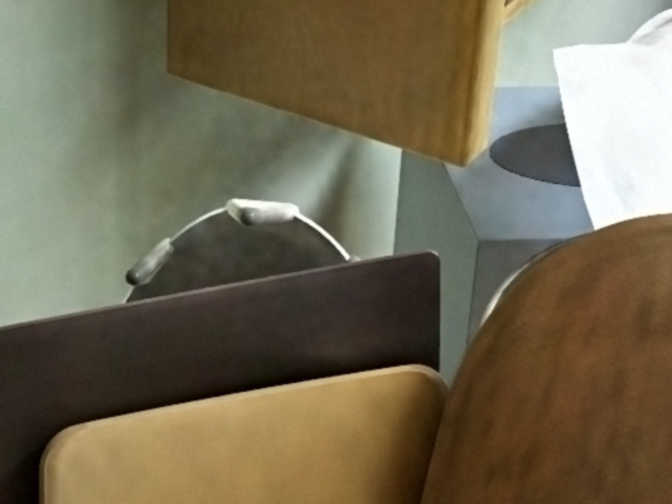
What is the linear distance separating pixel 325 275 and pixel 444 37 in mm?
251

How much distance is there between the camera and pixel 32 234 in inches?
19.86

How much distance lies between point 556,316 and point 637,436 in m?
0.02

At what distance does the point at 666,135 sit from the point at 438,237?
0.303ft

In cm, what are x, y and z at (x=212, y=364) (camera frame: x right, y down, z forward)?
(-1.6, 1.5, 23.9)

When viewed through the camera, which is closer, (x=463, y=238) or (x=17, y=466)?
(x=17, y=466)

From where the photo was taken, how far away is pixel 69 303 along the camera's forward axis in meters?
0.53

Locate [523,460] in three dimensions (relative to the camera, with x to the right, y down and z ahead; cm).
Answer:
(2.5, 2.7, 24.1)

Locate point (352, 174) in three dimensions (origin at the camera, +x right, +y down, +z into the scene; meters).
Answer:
(0.006, -0.029, 0.680)

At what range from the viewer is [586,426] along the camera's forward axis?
0.24 metres

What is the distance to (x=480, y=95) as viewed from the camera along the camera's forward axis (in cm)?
49.1

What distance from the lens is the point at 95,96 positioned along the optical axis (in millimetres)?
512

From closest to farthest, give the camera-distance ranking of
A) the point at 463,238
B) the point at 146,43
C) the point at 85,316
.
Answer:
1. the point at 85,316
2. the point at 146,43
3. the point at 463,238

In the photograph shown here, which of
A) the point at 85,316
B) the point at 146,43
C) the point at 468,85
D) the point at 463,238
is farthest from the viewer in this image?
the point at 463,238

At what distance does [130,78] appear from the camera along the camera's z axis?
525mm

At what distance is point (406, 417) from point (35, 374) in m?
0.05

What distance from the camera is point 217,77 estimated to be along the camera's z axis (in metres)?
0.53

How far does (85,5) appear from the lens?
0.49 metres

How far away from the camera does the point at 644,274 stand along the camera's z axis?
240 mm

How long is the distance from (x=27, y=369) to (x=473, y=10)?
10.65 inches

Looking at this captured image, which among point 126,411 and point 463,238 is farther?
point 463,238

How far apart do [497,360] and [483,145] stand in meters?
0.27
